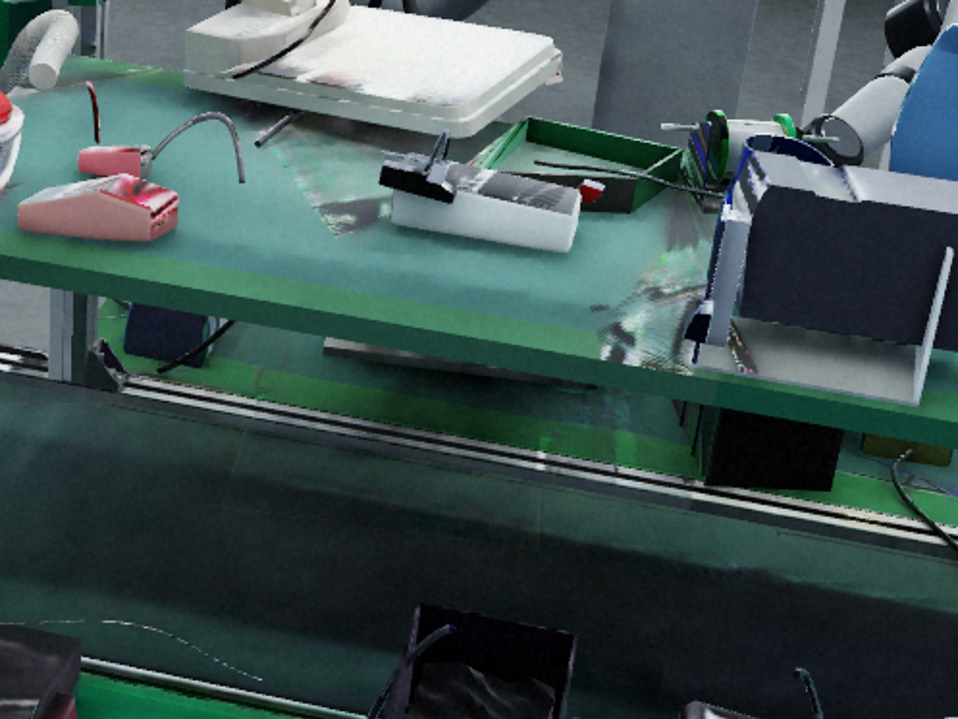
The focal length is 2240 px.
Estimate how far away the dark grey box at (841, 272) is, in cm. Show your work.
Actual size ~ 16.6 cm
Endpoints: (822, 391), (859, 168)
Size in pixels = sqrt((859 - 822)**2 + (391 - 168)**2) = 226 px
Distance = focal length * actual size / size in pixels = 2240 * 16.6 / 226 = 164.5 cm
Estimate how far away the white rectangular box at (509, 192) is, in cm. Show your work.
Actual size ~ 16.3 cm
Endpoints: (381, 170), (579, 204)
Size in pixels = sqrt((579 - 381)**2 + (204 - 170)**2) = 201 px
Distance = focal length * actual size / size in pixels = 2240 * 16.3 / 201 = 181.7 cm
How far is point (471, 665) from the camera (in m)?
1.798
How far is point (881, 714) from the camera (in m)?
1.911
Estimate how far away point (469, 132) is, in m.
1.899
